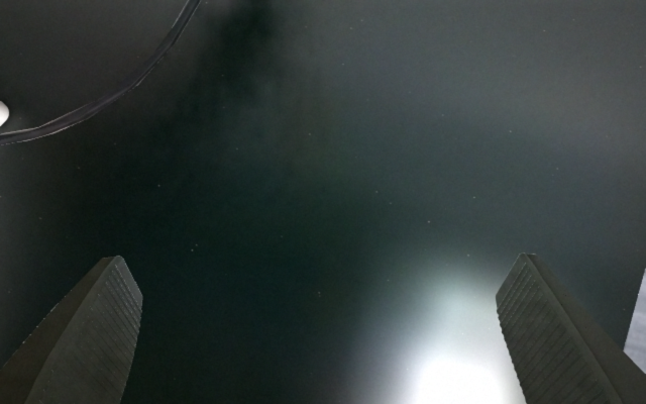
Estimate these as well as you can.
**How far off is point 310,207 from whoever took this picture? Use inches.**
Its depth is about 12.5 inches.

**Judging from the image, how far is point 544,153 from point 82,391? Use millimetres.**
roughly 318 millimetres

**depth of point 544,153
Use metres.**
Close to 0.317 metres.

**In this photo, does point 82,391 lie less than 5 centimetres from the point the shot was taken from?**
No

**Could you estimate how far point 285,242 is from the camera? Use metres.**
The camera is 0.316 metres from point 285,242.

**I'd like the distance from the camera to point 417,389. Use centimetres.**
Depth: 31.1 centimetres.

